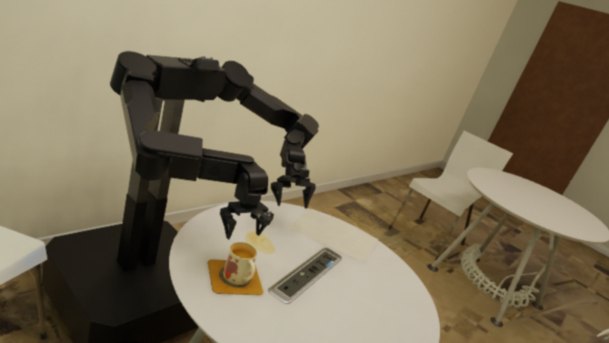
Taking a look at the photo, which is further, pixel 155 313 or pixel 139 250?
pixel 139 250

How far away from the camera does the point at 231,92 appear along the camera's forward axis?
1.68m

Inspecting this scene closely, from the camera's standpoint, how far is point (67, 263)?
1841mm

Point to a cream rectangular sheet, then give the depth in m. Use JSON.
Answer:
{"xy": [345, 239], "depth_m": 1.726}

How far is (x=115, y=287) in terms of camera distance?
1800 mm

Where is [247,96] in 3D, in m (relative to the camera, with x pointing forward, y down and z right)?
(1.706, -0.286, -0.219)

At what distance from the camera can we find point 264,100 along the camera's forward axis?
5.679 ft

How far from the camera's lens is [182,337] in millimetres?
1976

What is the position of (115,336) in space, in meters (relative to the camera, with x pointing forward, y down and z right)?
(1.658, 0.625, -0.717)

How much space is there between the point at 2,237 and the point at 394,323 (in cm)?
140.2

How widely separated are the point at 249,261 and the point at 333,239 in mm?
511

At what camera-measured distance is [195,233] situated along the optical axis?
1471mm

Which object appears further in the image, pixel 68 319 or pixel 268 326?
pixel 68 319

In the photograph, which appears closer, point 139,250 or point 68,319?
point 68,319

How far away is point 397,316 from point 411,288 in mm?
186

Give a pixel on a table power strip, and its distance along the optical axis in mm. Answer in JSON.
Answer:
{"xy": [296, 280], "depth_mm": 1400}

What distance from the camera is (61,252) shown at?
1887 mm

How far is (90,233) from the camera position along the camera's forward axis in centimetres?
205.6

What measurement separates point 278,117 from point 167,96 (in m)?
0.47
